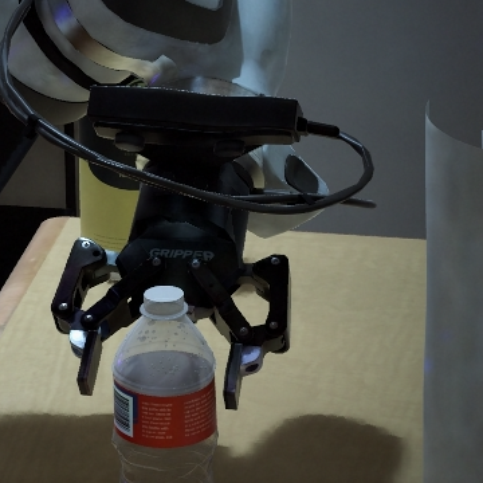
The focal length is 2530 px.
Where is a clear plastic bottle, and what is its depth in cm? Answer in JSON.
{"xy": [177, 362], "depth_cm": 153.7}
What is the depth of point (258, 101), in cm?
156.8
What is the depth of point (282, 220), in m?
1.698
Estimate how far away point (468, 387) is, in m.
1.607
